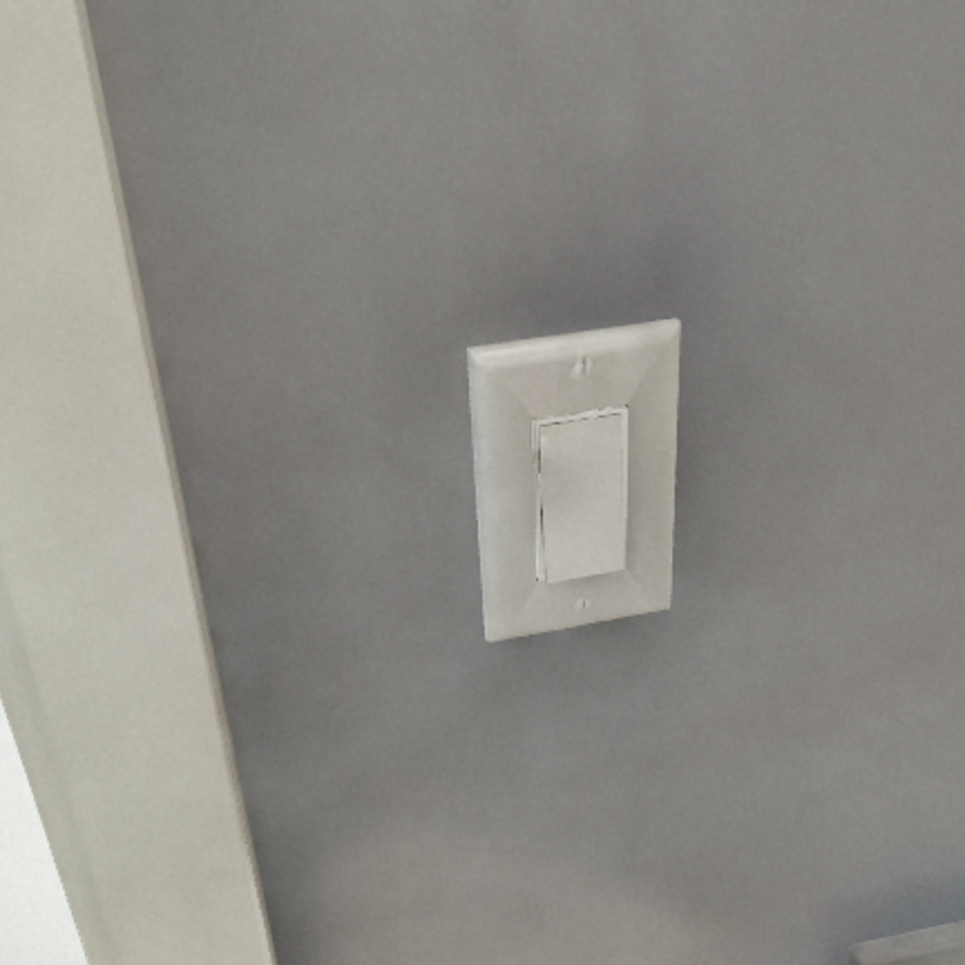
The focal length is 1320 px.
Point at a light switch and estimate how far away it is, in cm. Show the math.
Pixel: (593, 512)
Opposite edges: (541, 498), (620, 497)
Span in pixels = √((620 - 541)² + (498 - 497)²) = 79 px
True span ≈ 2.9 cm
Depth = focal length × true span / span in pixels = 1320 × 2.9 / 79 = 48.5 cm
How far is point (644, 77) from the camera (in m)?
0.39
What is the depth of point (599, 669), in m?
0.51
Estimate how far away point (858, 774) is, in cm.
58.7
